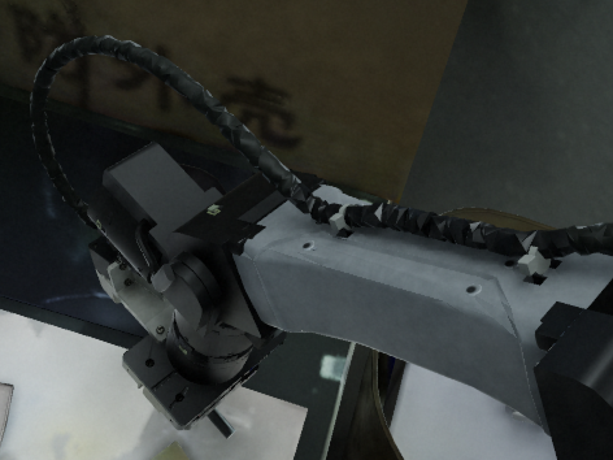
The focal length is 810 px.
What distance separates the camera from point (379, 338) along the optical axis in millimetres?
347

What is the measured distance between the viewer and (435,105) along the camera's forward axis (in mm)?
2038

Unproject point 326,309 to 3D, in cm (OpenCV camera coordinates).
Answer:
(0.9, 3.5, 36.4)

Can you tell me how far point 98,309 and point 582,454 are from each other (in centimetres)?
54.2

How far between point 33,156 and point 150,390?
14.16 inches

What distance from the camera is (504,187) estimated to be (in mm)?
1909

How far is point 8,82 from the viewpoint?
0.858 meters

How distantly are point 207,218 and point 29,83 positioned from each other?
521 mm

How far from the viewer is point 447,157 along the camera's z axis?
76.40 inches

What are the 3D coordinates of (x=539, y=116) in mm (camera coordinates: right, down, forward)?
(603, -295, 2066)

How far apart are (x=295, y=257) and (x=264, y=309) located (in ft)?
0.150

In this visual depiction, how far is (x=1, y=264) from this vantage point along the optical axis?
2.412 feet

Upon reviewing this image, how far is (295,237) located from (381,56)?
0.372m

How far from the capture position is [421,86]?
0.712 m

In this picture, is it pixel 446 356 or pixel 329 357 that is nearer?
pixel 446 356

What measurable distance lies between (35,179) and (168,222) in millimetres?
376

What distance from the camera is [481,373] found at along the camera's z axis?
304mm

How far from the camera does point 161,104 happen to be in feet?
2.687

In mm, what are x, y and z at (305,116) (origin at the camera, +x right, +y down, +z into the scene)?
(0, -110, 776)
